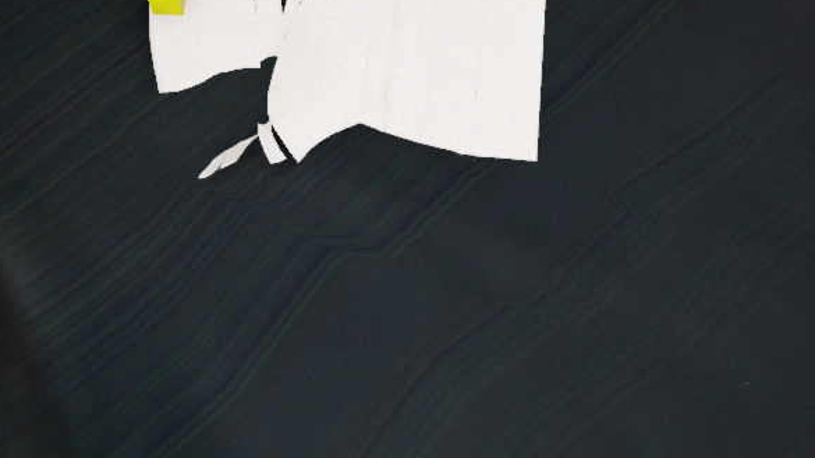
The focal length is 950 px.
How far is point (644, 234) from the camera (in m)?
0.385
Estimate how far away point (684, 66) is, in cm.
40.5
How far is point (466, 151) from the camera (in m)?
0.382
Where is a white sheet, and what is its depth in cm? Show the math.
Location: (503, 7)
Endpoints: (149, 17), (544, 17)
Apparent size = 544 - 149 = 395 px
Actual size: about 15.9 cm
Distance from the camera = focal length * actual size / apparent size = 950 * 15.9 / 395 = 38.2 cm
